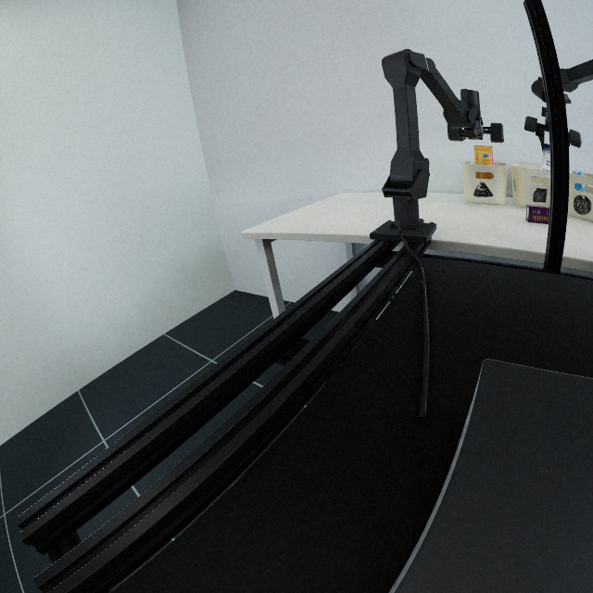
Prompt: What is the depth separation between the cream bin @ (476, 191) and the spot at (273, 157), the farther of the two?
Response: 79.0 cm

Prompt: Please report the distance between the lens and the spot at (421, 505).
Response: 15.3 cm

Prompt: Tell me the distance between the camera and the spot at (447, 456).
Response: 18.2 cm

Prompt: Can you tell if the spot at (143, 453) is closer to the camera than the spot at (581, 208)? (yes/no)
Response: Yes

